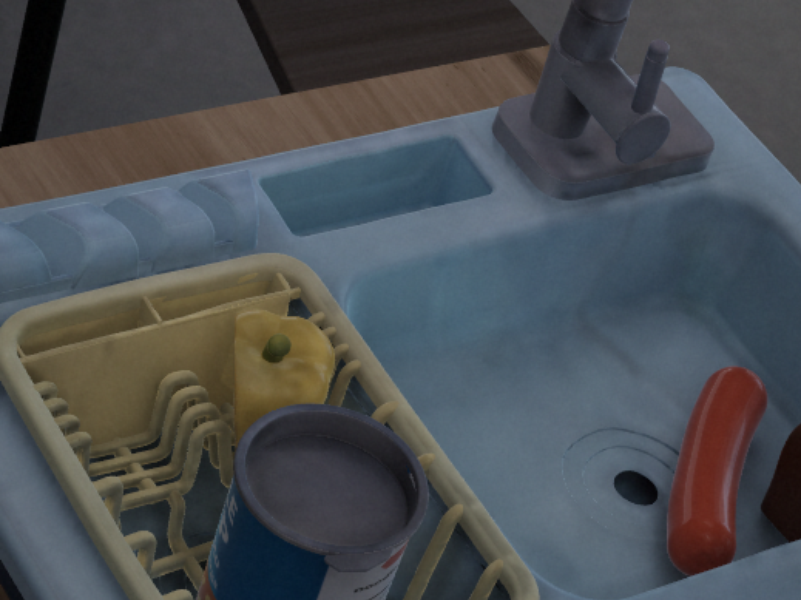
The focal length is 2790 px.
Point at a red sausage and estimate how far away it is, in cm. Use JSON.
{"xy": [709, 540], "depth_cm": 103.4}
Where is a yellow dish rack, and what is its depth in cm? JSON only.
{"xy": [138, 346], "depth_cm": 98.2}
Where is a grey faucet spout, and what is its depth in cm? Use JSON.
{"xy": [605, 14], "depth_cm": 108.9}
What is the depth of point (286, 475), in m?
0.92
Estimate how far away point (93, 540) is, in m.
0.91
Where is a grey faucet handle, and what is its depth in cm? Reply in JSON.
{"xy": [653, 67], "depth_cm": 106.6}
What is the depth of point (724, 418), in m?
1.09
